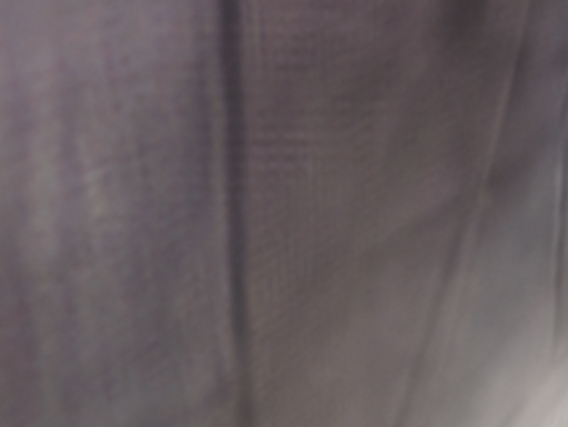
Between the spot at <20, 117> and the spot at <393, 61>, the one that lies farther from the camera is the spot at <393, 61>.
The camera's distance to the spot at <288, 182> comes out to 3.7 inches.
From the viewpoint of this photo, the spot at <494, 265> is 5.5 inches away.
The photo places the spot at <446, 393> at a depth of 5.5 inches.
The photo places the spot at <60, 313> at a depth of 3.1 inches.
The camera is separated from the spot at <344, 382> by 4.6 inches.
